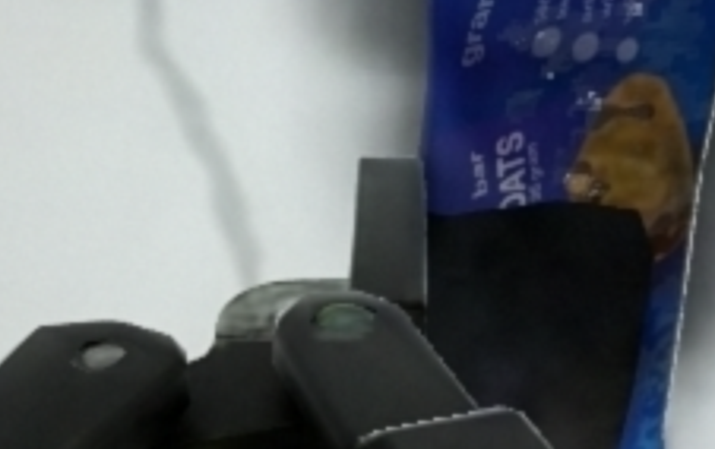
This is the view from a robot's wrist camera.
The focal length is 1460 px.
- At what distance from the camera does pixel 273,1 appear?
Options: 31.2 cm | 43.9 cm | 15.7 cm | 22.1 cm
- 22.1 cm
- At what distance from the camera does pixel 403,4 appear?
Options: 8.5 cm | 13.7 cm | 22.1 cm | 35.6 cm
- 22.1 cm
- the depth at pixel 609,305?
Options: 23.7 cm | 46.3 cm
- 23.7 cm
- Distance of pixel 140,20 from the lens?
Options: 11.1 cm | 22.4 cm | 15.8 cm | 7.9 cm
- 22.4 cm
